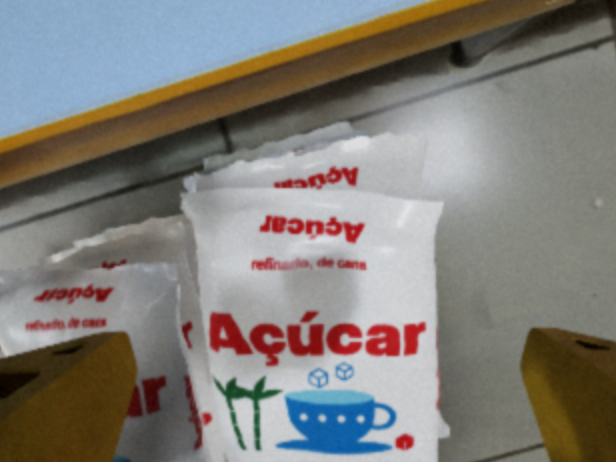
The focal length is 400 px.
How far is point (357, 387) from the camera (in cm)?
23.6
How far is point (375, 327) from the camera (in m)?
0.228
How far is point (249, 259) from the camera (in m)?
0.215
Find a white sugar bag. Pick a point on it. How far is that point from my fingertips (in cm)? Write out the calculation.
Where the fingertips would meet: pixel (328, 343), depth ~ 9.4 cm
White sugar bag: pixel (363, 415), depth ~ 23.9 cm
Ahead = object depth - fingertip depth = 23.9 - 9.4 = 14.5 cm
Right of the fingertips ~ 2.5 cm
Down from the fingertips ~ 8.9 cm
Straight-line distance = sqrt(ahead**2 + right**2 + down**2) = sqrt(14.5**2 + 2.5**2 + 8.9**2) = 17.2 cm
